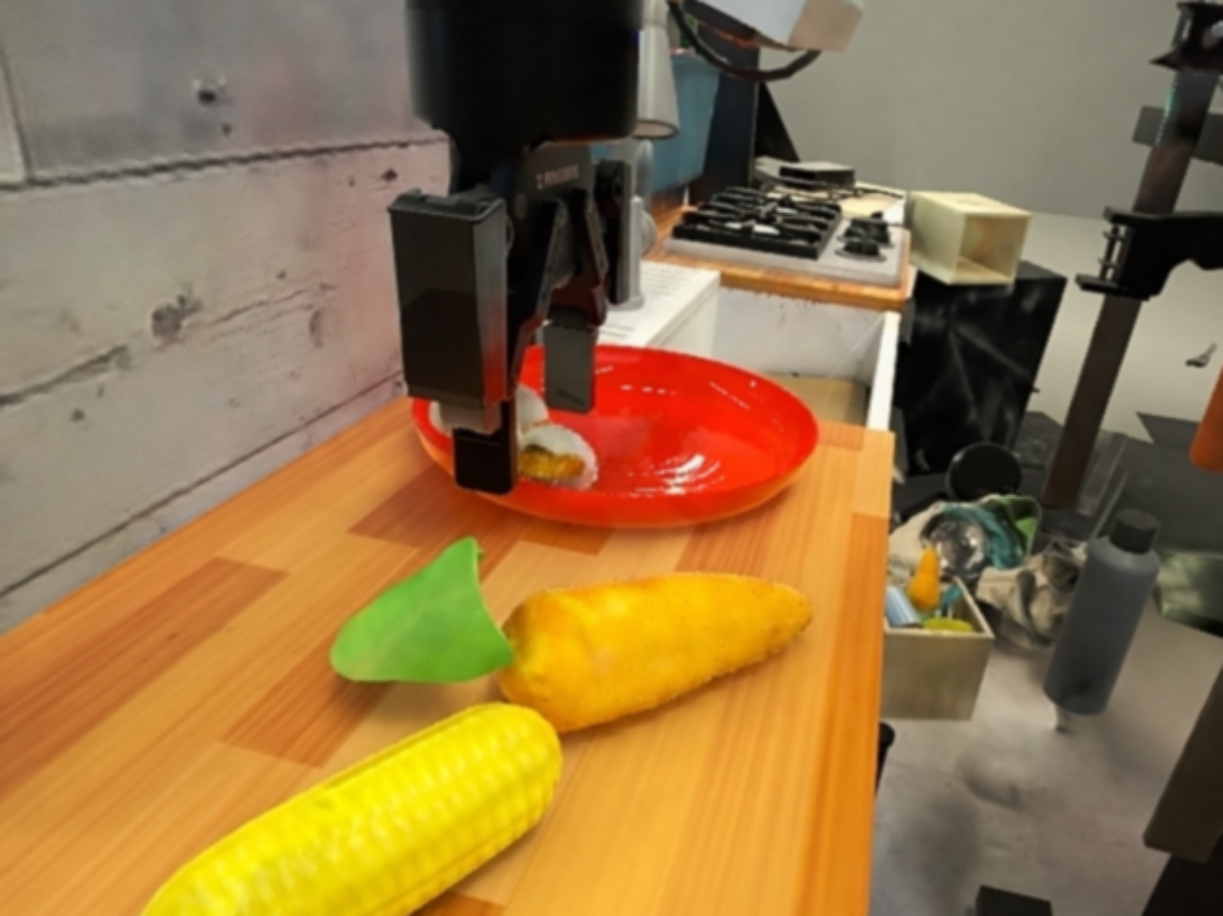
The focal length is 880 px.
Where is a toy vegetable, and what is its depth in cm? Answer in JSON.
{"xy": [586, 658], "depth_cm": 22.1}
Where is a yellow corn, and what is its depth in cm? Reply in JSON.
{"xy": [275, 887], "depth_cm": 15.7}
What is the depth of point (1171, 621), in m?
1.39
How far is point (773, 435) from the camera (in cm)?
43.5
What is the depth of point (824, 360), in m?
0.79
